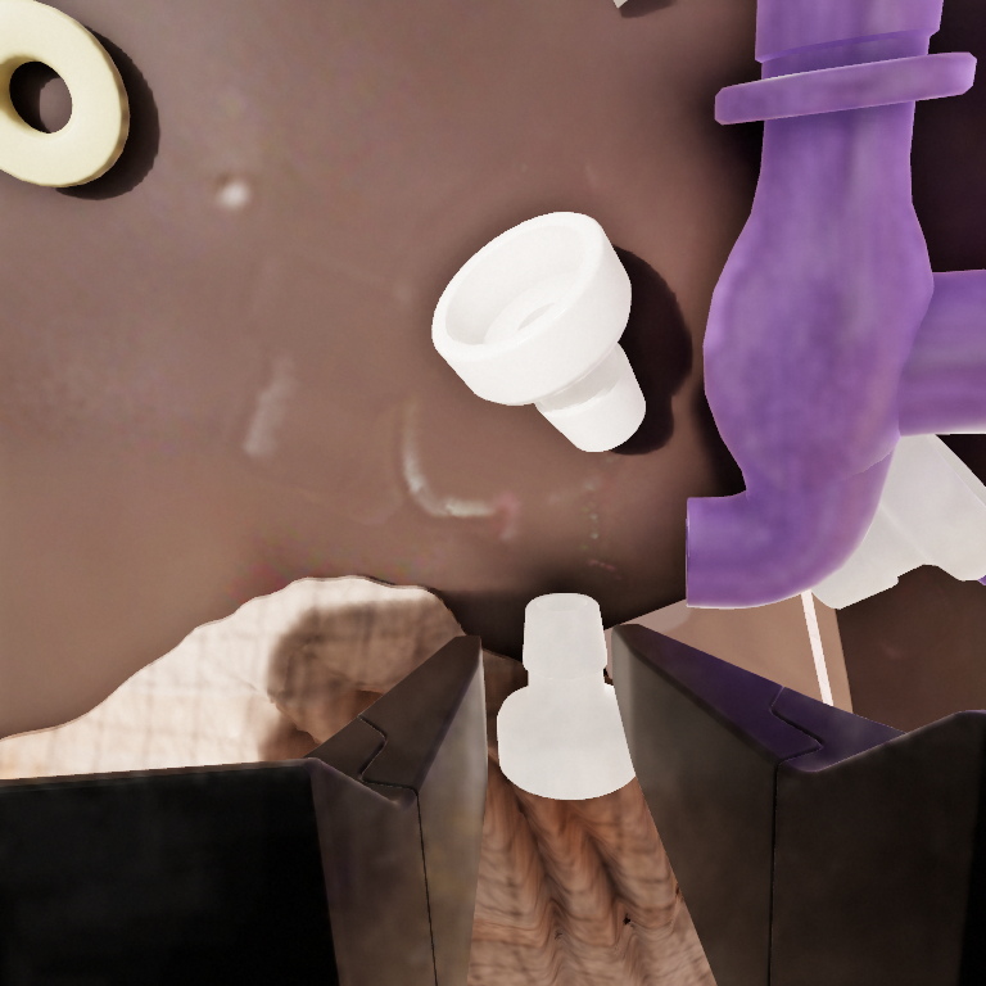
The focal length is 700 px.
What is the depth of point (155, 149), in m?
0.088
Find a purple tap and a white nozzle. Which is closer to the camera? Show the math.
Purple tap: at (826, 353), depth: about 8.2 cm
White nozzle: at (543, 719), depth: about 11.4 cm
Compare the depths: 8.2 < 11.4
Closer: purple tap
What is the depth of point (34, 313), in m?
0.095
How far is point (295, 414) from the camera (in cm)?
10.5
